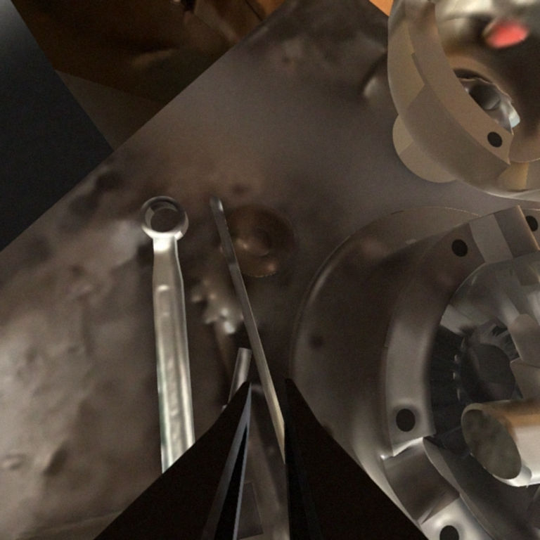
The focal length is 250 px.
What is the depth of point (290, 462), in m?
0.083
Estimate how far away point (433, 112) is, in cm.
11.5
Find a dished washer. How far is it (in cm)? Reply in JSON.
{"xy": [280, 249], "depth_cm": 16.6}
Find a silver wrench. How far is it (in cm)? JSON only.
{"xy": [168, 289], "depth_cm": 14.3}
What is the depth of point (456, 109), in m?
0.111
